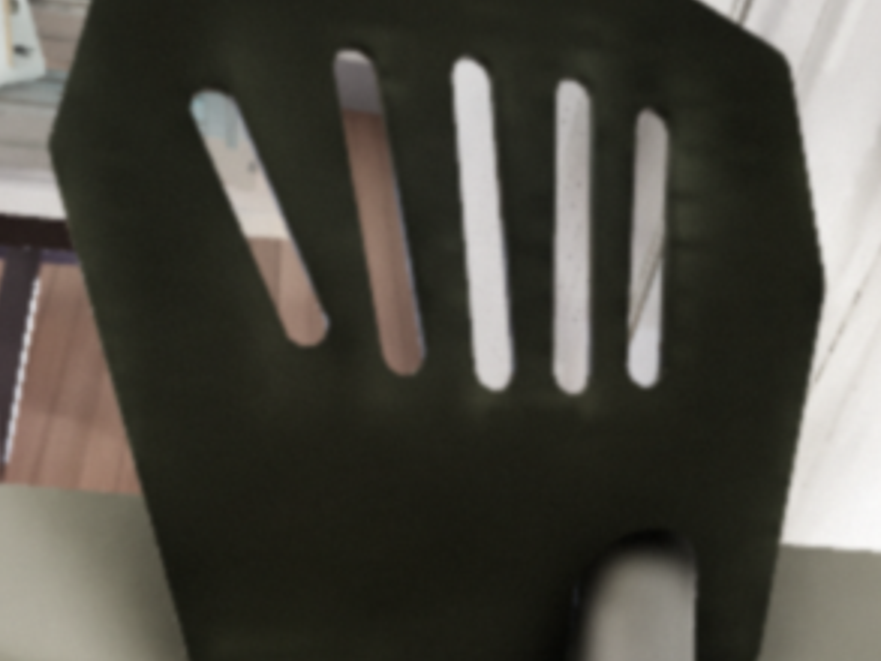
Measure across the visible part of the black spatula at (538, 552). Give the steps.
Actual span ≈ 7.2 cm
Endpoints: (157, 552), (778, 552)
Span in the image = 778 - 157 = 621 px
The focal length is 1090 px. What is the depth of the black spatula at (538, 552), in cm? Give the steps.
Depth = focal length × actual span / span in the image = 1090 × 7.2 / 621 = 12.6 cm
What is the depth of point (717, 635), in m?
0.129
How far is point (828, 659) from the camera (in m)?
0.139
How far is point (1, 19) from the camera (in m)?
0.752
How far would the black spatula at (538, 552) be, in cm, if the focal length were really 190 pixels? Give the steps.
Depth = focal length × actual span / span in the image = 190 × 7.2 / 621 = 2.2 cm
